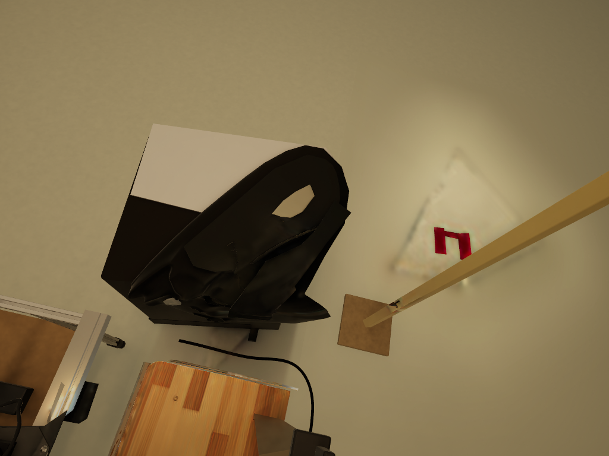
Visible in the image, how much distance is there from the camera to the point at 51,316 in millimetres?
638

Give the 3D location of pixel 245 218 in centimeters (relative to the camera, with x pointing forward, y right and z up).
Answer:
(76.2, -12.7, 2.1)

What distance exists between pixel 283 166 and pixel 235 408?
52.8 centimetres

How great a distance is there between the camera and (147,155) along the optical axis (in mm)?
851

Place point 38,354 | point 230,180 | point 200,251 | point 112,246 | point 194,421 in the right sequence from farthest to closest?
point 38,354 > point 230,180 > point 112,246 > point 200,251 > point 194,421

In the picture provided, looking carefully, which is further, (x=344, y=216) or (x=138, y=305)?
(x=138, y=305)

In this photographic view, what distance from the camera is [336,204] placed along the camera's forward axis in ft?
2.743

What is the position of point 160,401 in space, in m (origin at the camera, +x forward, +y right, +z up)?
(0.596, -0.243, -0.293)

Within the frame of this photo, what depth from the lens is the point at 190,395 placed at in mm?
606

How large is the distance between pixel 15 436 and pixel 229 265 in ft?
1.267

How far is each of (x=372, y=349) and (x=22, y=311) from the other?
96.8 centimetres

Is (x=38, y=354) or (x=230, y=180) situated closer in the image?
(x=230, y=180)

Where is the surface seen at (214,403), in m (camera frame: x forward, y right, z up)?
(0.606, -0.154, -0.303)

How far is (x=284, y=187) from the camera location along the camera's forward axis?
824mm

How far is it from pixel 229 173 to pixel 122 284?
0.344 m

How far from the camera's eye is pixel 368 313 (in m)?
1.254

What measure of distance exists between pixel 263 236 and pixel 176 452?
409mm

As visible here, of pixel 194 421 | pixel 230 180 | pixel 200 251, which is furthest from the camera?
pixel 230 180

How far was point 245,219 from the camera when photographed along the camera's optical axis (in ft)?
2.495

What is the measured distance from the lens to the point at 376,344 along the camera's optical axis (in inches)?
47.73

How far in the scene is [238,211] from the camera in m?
0.766

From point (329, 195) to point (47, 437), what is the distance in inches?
26.80

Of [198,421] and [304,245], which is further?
[304,245]
